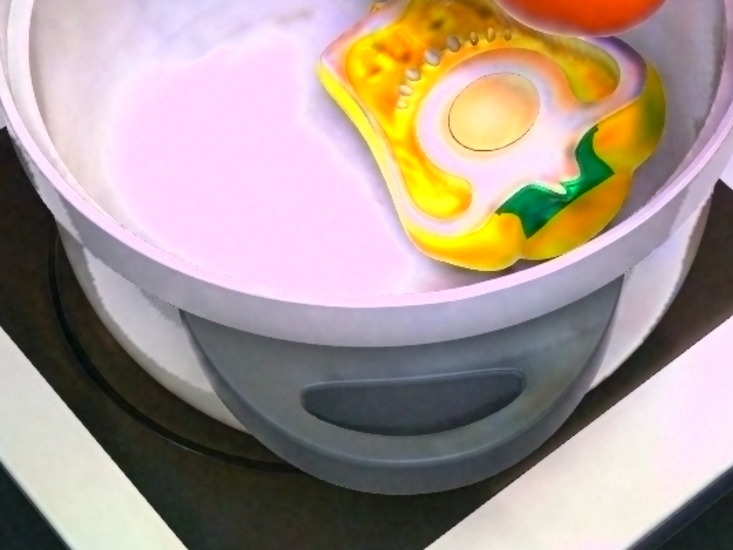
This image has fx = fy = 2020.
1. Quick check: how far is pixel [297, 450] from the yellow toy seen at [498, 102]?
(A) 61 mm (B) 88 mm (C) 30 mm (D) 43 mm
B
2. Estimate, in the real 3D scene, the distance from pixel [164, 272] to pixel [343, 514].
(A) 11 mm (B) 62 mm (C) 35 mm (D) 20 mm
B
3. How much farther from the camera is the yellow toy seen at [498, 102] than pixel [619, 26]?
(A) 326 mm (B) 186 mm (C) 107 mm
C
4. camera distance: pixel [343, 514] less than pixel [394, 380]?
(A) Yes (B) No
B
5. Distance of pixel [234, 208] from the lens?
(A) 741 mm (B) 3339 mm (C) 1573 mm (D) 349 mm
D
6. What's the z-distance of pixel [249, 125] from the camera?
(A) 745 mm (B) 3201 mm (C) 1544 mm (D) 359 mm
D
